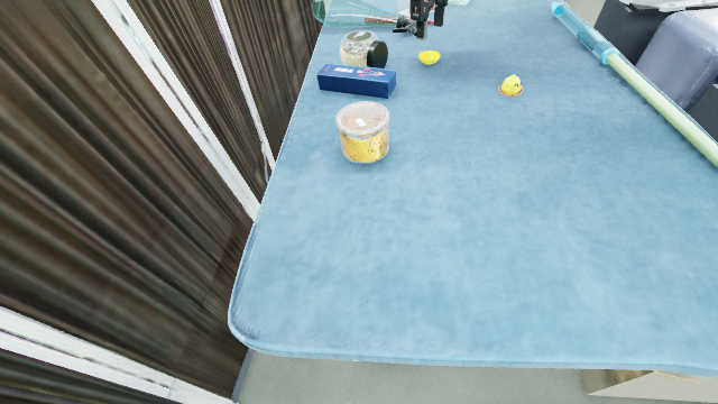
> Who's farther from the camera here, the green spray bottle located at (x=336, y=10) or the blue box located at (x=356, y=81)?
the green spray bottle
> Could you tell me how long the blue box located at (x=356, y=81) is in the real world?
171 mm
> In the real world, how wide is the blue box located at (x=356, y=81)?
60 mm
